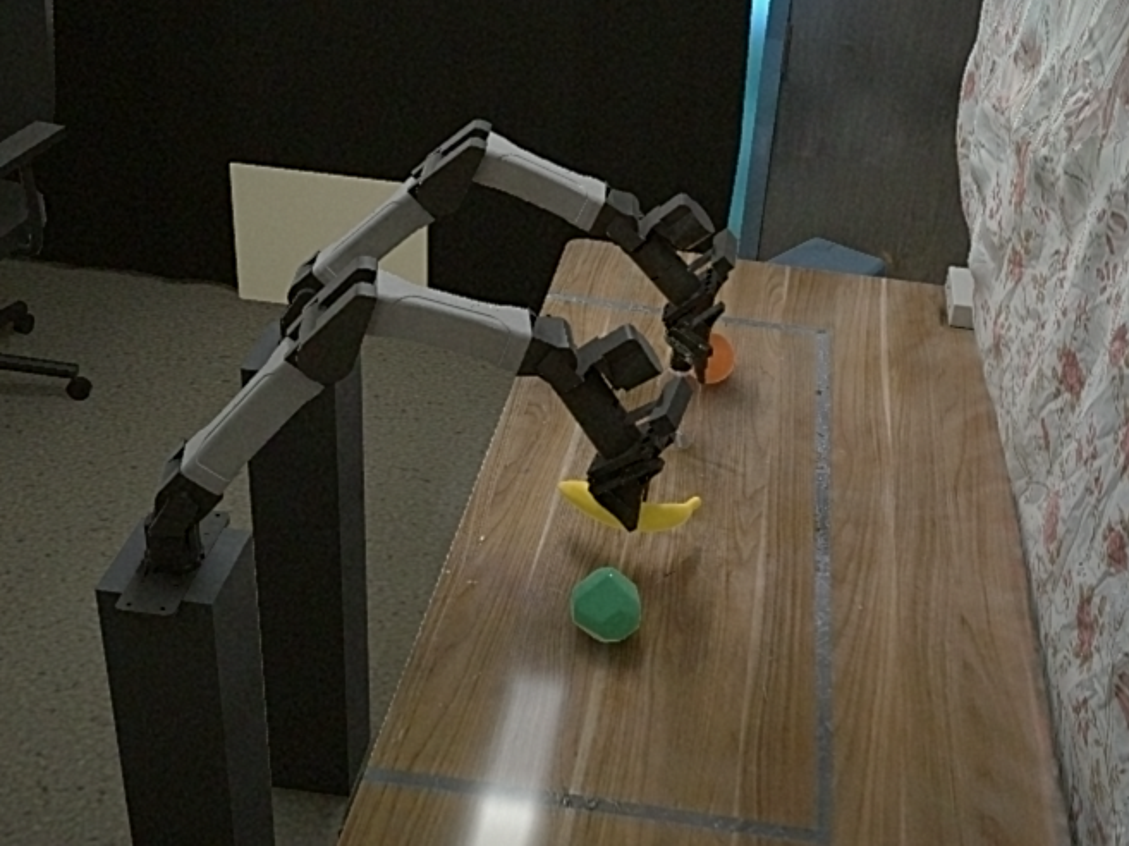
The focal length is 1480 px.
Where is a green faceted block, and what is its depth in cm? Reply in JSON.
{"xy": [609, 606], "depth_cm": 167.8}
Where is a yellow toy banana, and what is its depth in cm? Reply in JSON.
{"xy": [646, 521], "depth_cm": 180.5}
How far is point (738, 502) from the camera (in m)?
1.978
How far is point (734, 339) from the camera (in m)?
2.347
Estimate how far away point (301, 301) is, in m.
2.130
